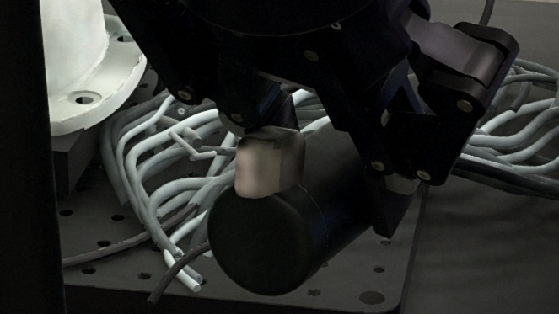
Tell me if the black cylinder seen at (275, 244) is nearer to the camera than 90 cm. Yes.
How far is the surface at (283, 268) from where the picture was taken? 55.9 cm.
Depth estimate for the surface at (252, 311), please. 73.9 cm.
Let me know the depth of the surface at (526, 256). 80.8 cm.
